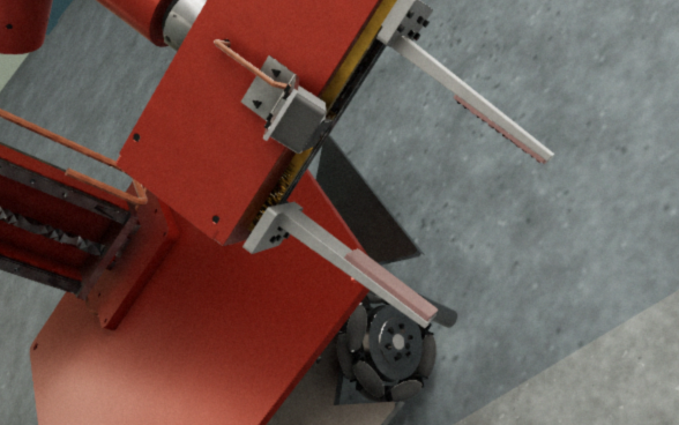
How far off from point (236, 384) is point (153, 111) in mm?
479

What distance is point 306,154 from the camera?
1.402ft

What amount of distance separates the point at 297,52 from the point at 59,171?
736 millimetres

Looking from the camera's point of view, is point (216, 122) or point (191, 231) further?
point (191, 231)

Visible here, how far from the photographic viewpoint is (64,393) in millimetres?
1169

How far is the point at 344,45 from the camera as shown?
1.304 ft

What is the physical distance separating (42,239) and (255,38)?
0.780 meters

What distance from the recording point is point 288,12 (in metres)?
0.405

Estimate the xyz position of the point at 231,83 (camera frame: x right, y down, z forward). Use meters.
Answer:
(-0.053, -0.063, 0.418)

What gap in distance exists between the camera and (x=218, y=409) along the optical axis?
86.1 centimetres

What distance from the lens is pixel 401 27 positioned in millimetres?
391

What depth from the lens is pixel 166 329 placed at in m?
1.013

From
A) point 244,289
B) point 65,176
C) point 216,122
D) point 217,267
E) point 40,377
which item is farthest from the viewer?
point 40,377

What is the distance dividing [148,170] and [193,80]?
0.053m

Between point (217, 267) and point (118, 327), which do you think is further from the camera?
point (118, 327)

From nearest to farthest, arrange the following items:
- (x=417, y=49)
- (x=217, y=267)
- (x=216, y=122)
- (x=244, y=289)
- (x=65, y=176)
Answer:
(x=417, y=49)
(x=216, y=122)
(x=244, y=289)
(x=217, y=267)
(x=65, y=176)

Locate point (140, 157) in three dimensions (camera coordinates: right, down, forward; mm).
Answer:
(-102, -28, 438)

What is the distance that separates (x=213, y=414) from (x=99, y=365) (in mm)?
311

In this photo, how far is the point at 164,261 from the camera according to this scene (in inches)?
42.87

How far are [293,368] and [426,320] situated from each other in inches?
15.83

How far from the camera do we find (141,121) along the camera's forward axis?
1.431 feet

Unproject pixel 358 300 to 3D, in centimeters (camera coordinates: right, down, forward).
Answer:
(1.8, 8.2, 76.2)
